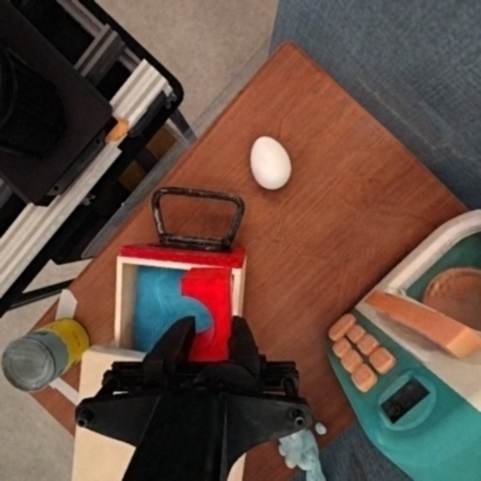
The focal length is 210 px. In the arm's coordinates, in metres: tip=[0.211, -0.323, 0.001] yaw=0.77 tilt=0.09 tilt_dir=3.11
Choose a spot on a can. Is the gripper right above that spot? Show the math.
Can: pixel (69, 337)
Going straight down, the gripper lands at: (226, 297)
Gap right in the picture ~ -0.199 m
Gap up in the picture ~ -0.062 m
Picture right, in the arm's axes = (cos(yaw), sin(yaw)) = (cos(0.77), sin(0.77)) = (0.718, 0.696)
Picture up, in the arm's axes = (-sin(yaw), cos(yaw)) = (-0.696, 0.718)
Move = gap right * picture right + gap up * picture up = -0.199 * (0.718, 0.696) + (-0.062) * (-0.696, 0.718) = (-0.100, -0.183) m
New position = tip + move = (0.211, -0.323) + (-0.100, -0.183) = (0.111, -0.506) m
Distance to move = sqrt((-0.100)**2 + (-0.183)**2) = 0.209 m
Lined up (within 0.02 m)? 0.209 >= 0.02, so no
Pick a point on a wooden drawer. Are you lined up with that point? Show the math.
Wooden drawer: pixel (169, 254)
Going straight down, the gripper lands at: (226, 297)
Gap right in the picture ~ -0.045 m
Gap up in the picture ~ 0.052 m
Picture right, in the arm's axes = (cos(yaw), sin(yaw)) = (cos(0.77), sin(0.77)) = (0.718, 0.696)
Picture up, in the arm's axes = (-sin(yaw), cos(yaw)) = (-0.696, 0.718)
Move = gap right * picture right + gap up * picture up = -0.045 * (0.718, 0.696) + 0.052 * (-0.696, 0.718) = (-0.069, 0.006) m
New position = tip + move = (0.211, -0.323) + (-0.069, 0.006) = (0.142, -0.317) m
Distance to move = sqrt((-0.069)**2 + 0.006**2) = 0.069 m
Lined up (within 0.02 m)? 0.069 >= 0.02, so no
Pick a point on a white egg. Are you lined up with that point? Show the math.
White egg: pixel (263, 167)
Going straight down, the gripper lands at: (226, 297)
Gap right in the picture ~ 0.040 m
Gap up in the picture ~ 0.137 m
Picture right, in the arm's axes = (cos(yaw), sin(yaw)) = (cos(0.77), sin(0.77)) = (0.718, 0.696)
Picture up, in the arm's axes = (-sin(yaw), cos(yaw)) = (-0.696, 0.718)
Move = gap right * picture right + gap up * picture up = 0.040 * (0.718, 0.696) + 0.137 * (-0.696, 0.718) = (-0.067, 0.126) m
New position = tip + move = (0.211, -0.323) + (-0.067, 0.126) = (0.144, -0.197) m
Distance to move = sqrt((-0.067)**2 + 0.126**2) = 0.143 m
Lined up (within 0.02 m)? 0.143 >= 0.02, so no
